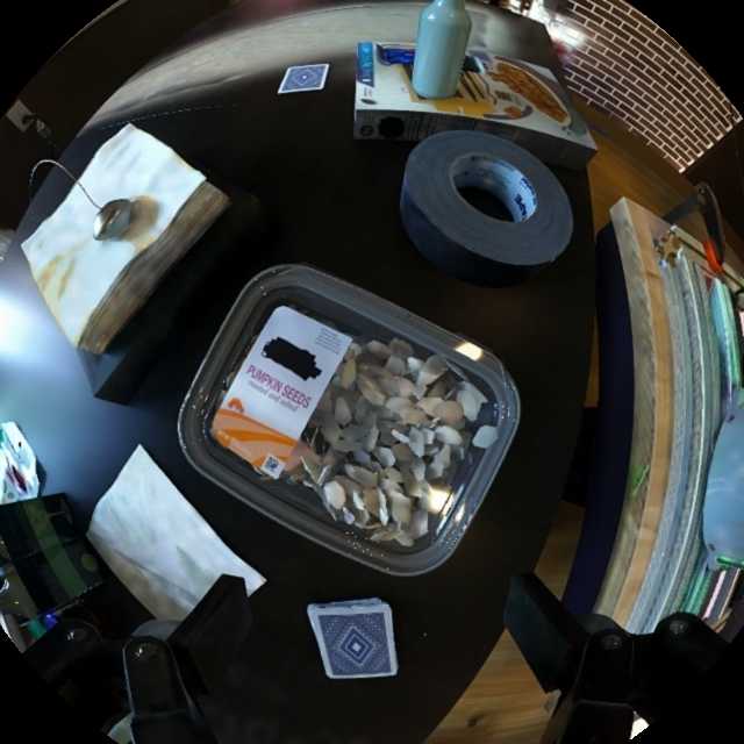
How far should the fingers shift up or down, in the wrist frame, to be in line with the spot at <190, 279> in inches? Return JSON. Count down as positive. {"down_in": -6.2}
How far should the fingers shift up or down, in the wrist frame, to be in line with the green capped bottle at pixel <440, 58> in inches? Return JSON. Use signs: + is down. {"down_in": -14.5}
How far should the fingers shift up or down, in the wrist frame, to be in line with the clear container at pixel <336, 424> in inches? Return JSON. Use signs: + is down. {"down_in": -2.0}
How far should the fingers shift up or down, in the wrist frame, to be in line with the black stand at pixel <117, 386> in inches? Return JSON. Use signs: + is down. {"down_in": -2.8}
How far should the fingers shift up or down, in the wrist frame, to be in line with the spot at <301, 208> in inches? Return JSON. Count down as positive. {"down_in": -9.4}
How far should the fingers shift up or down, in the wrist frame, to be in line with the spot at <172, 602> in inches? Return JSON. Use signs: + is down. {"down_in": 5.7}
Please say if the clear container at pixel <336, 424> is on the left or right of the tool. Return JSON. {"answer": "left"}
